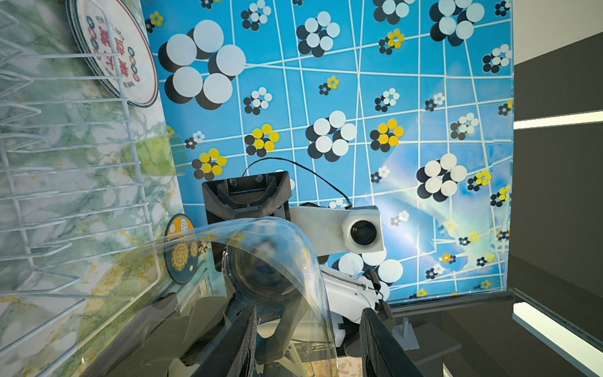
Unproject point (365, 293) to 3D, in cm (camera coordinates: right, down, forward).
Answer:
(10.2, 16.6, 39.2)

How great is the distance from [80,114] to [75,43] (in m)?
0.11

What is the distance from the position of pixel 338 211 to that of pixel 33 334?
28.1cm

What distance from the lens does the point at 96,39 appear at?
0.40m

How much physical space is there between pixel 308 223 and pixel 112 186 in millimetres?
241

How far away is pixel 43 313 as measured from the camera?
0.28 m

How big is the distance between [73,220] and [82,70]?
0.766ft

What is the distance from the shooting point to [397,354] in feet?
0.22

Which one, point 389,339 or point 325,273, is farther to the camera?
point 325,273

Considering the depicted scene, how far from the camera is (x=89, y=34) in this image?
1.264 ft

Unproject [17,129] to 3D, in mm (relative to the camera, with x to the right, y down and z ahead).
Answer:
(-323, -67, 281)

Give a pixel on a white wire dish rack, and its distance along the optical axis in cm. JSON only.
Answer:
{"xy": [17, 293], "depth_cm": 20.8}

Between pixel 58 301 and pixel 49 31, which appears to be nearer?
pixel 58 301

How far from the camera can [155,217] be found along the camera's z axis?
1.721 feet

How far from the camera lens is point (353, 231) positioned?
0.20m

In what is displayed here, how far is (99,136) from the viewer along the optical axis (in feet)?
1.31

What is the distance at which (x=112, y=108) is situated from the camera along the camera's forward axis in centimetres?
43.8

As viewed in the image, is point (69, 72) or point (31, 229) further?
point (69, 72)
